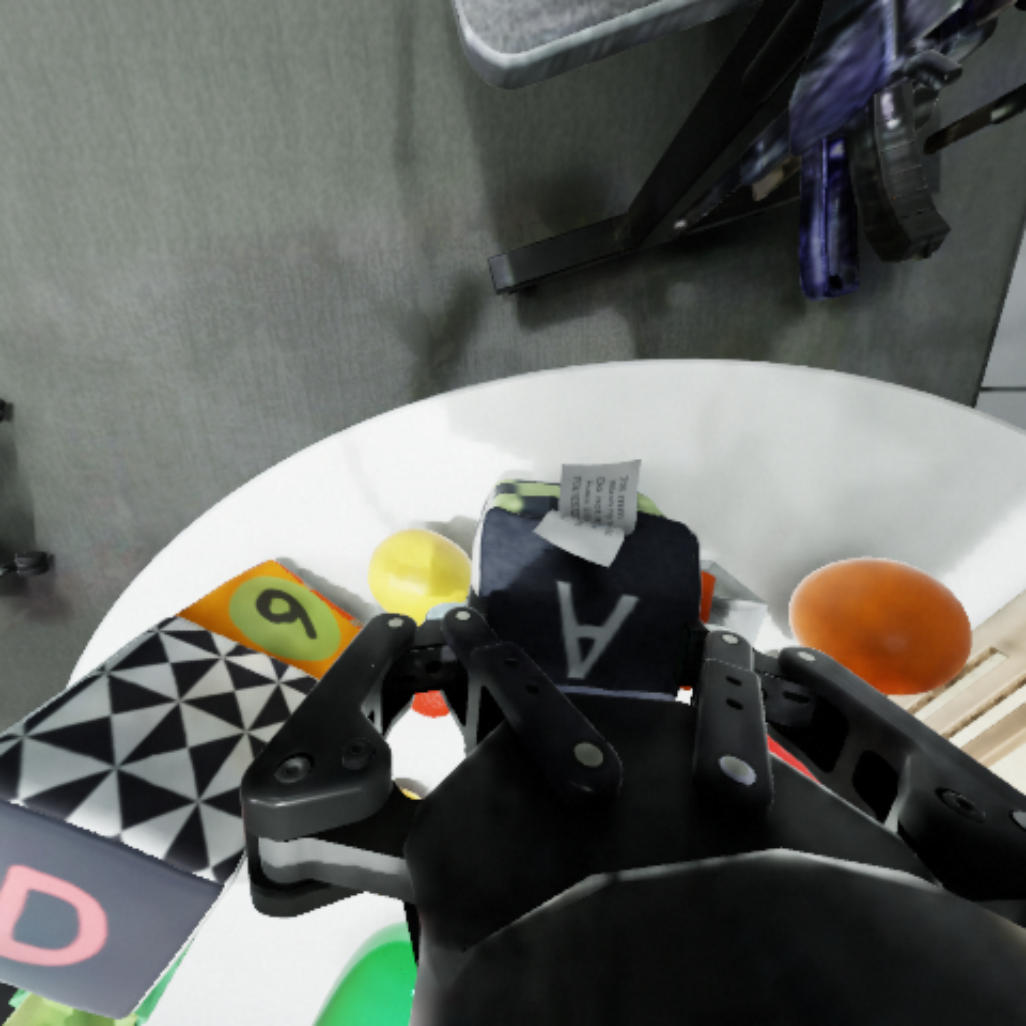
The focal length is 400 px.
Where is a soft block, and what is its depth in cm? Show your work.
Location: (90, 915)
Edges: (4, 732), (224, 897)
Size in the image = √((224 - 4)² + (897 - 732)²) = 275 px
Actual size ≈ 7.7 cm
Depth = focal length · actual size / size in the image = 400 · 7.7 / 275 = 11.2 cm
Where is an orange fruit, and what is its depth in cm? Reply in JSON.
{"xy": [905, 627], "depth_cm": 18.7}
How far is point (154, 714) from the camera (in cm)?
13.4
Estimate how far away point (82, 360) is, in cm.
93.0
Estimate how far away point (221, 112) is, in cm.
79.1
